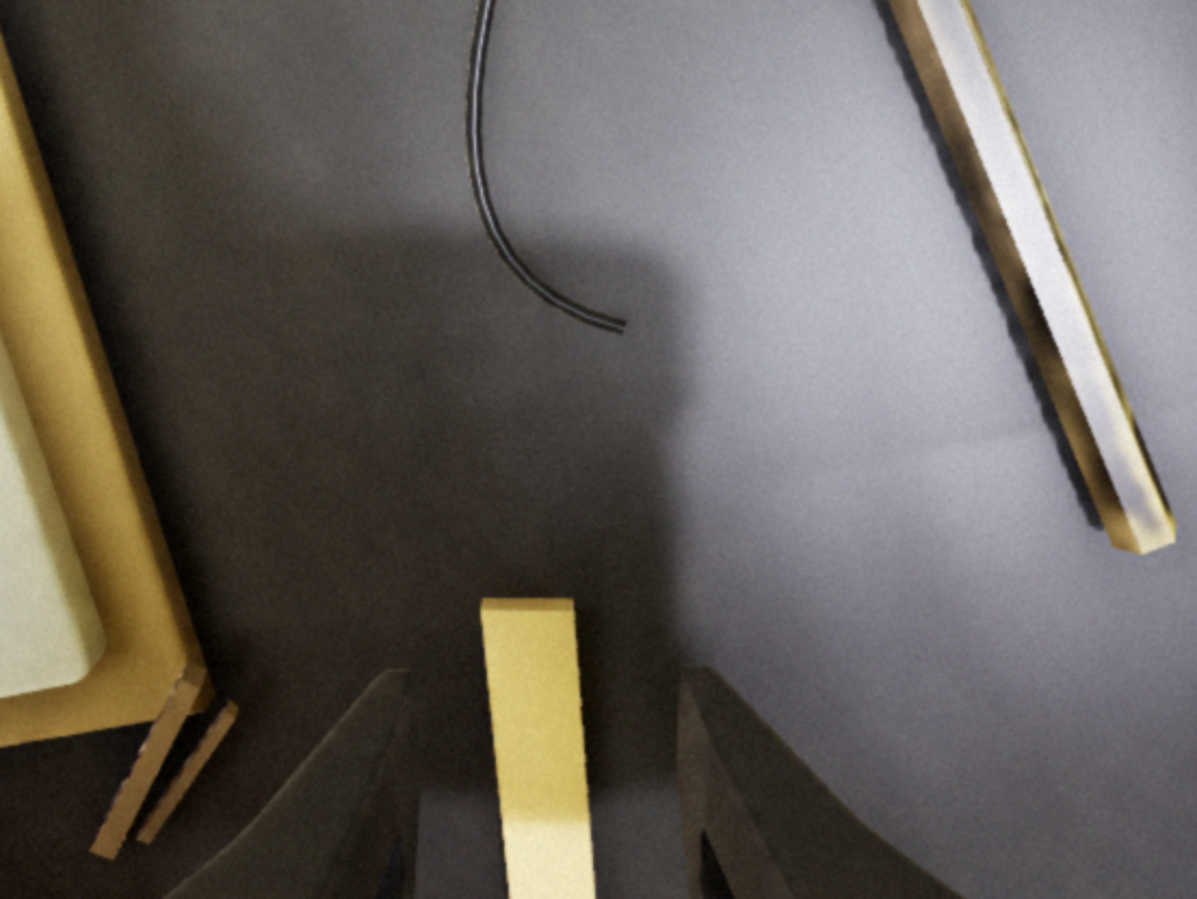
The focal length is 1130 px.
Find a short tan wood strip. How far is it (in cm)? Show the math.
Position in the image: (533, 676)
Endpoints: (506, 874), (593, 867)
Size in pixels = √((593 − 506)² + (874 − 867)²) = 87 px
Real size ≈ 1.1 cm
Depth = focal length × real size ÷ size in pixels = 1130 × 1.1 ÷ 87 = 14.3 cm
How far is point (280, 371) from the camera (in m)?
0.132
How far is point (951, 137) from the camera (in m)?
0.116
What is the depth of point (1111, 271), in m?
0.123
